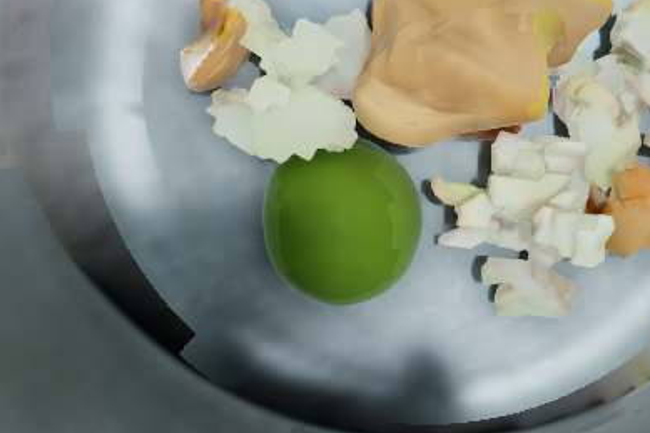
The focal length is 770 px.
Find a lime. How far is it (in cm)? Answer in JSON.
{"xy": [335, 231], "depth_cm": 22.5}
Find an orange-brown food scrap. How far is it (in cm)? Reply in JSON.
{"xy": [209, 71], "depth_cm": 22.2}
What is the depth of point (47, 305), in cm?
21.3
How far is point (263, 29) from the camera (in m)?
0.22
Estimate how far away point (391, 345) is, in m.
0.27
